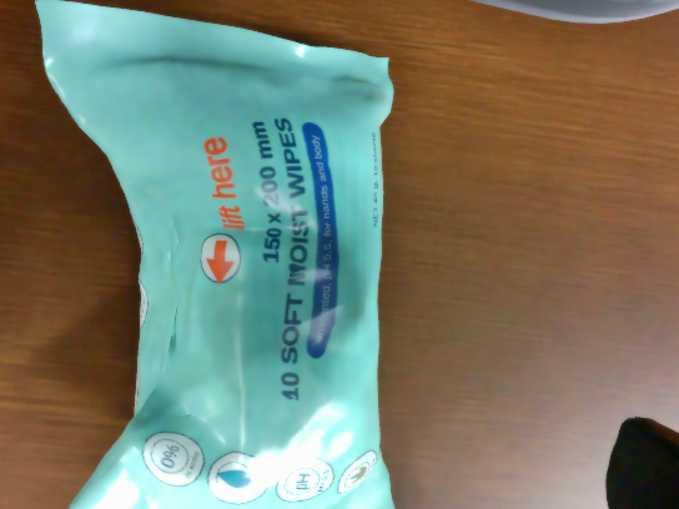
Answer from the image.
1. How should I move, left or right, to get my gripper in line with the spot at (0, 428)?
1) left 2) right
1)
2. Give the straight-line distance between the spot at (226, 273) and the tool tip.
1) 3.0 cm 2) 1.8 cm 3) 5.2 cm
3)
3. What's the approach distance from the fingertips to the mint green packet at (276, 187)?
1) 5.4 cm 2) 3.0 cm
1)
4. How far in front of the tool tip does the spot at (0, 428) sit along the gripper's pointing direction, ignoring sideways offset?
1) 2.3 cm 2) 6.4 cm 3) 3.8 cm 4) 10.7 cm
2)
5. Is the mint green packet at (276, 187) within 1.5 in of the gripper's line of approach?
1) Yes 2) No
1)
